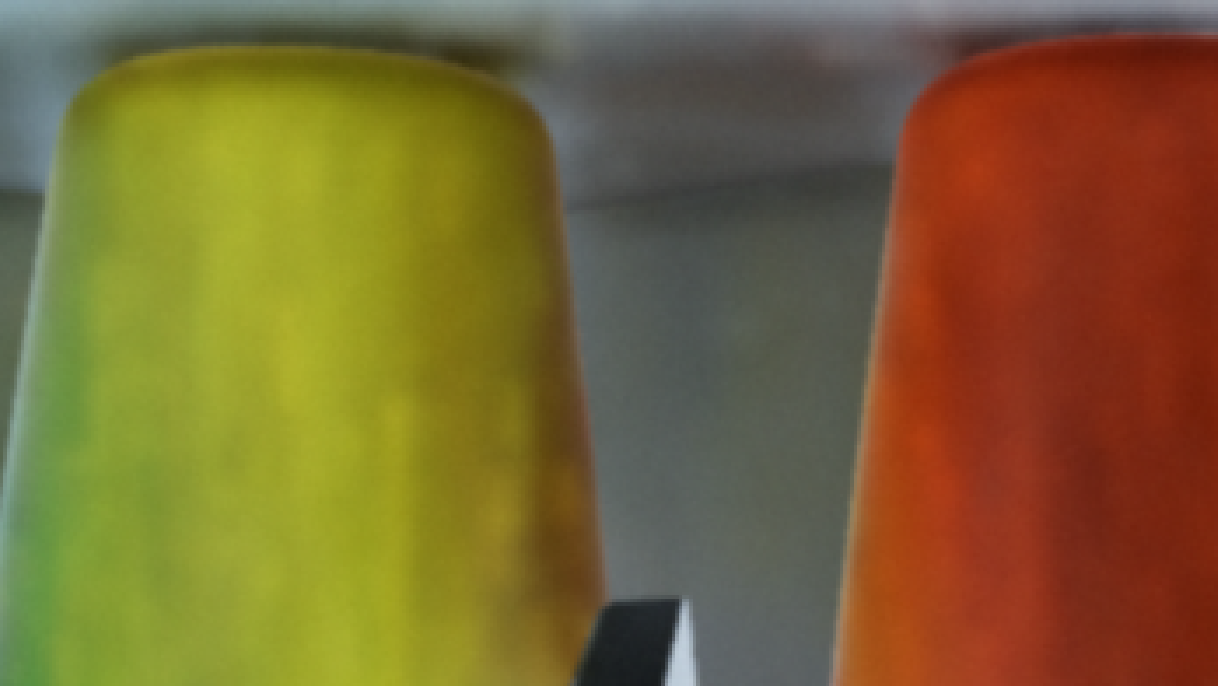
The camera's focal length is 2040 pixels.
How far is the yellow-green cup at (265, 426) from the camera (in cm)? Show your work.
True size ≈ 6.6 cm
Opposite edges: (18, 396), (594, 468)
Apparent size = √((594 − 18)² + (468 − 396)²) = 580 px
Distance from the camera = focal length × true size ÷ apparent size = 2040 × 6.6 ÷ 580 = 23.2 cm
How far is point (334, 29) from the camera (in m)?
0.227
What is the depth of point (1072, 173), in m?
0.219
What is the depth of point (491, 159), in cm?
23.9
